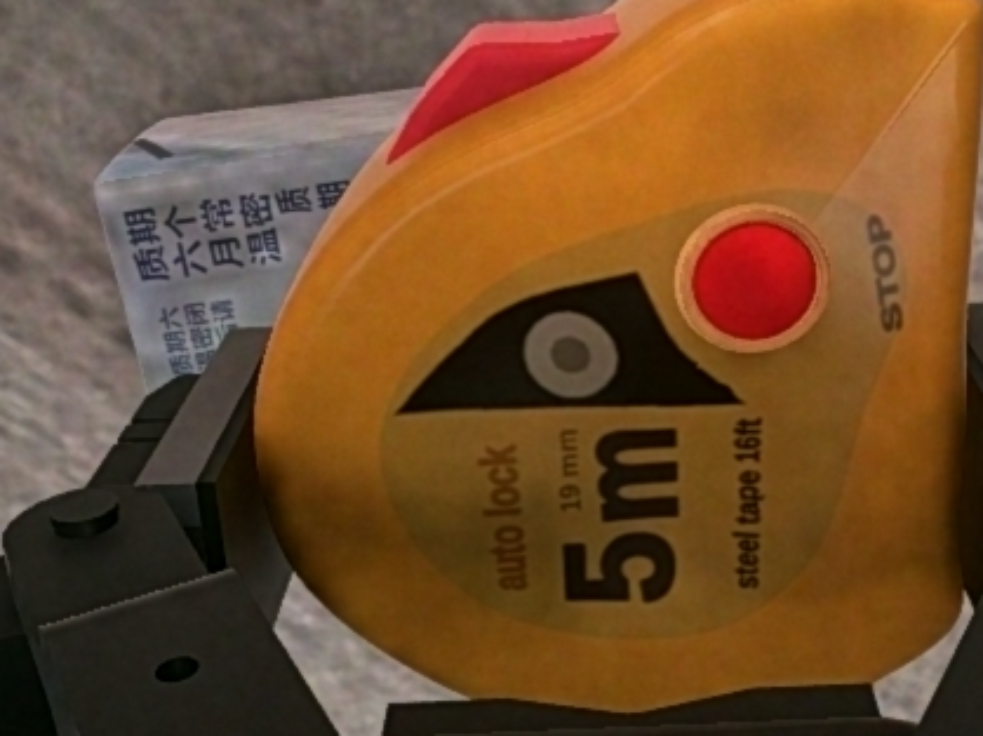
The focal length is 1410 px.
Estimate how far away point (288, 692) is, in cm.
8.0
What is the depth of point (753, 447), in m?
0.125
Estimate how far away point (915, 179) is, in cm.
11.8
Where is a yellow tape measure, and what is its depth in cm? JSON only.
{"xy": [669, 452], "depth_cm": 12.6}
